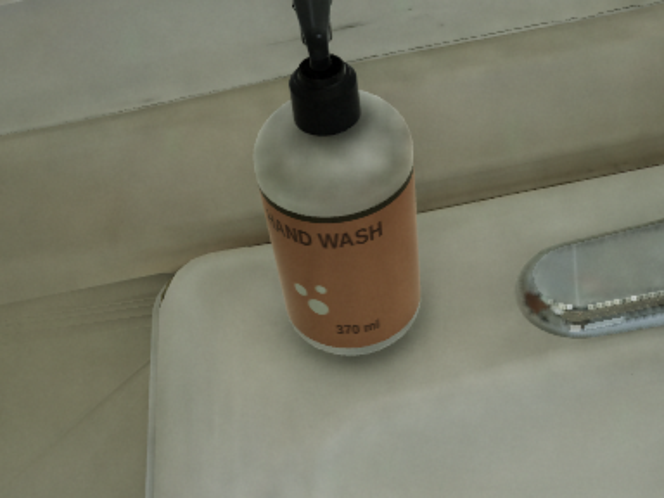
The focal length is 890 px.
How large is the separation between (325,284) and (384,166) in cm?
6.3

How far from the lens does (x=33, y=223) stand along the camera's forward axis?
49.5 centimetres

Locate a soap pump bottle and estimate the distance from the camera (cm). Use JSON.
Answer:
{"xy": [355, 270], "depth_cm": 38.0}

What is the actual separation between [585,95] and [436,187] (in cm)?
9.3

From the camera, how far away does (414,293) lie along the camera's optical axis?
41.8cm

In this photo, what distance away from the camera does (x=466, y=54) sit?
1.506 feet

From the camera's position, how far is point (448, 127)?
484 millimetres

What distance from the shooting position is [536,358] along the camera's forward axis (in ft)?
1.365

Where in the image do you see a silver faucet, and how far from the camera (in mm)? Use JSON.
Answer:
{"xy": [632, 286], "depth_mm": 421}

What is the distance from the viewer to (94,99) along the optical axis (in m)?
0.471

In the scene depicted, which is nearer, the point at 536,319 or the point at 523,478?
the point at 536,319

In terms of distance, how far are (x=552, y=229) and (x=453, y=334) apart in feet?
0.280

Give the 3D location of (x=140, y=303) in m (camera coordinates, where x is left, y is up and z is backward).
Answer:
(0.105, -0.030, -0.491)

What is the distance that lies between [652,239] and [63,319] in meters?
0.312

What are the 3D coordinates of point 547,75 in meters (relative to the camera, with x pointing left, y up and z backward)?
(-0.112, 0.090, -0.468)

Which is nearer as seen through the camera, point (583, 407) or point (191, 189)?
point (583, 407)

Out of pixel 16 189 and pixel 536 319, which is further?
pixel 16 189

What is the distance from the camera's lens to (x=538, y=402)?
16.46 inches

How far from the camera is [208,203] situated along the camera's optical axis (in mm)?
500
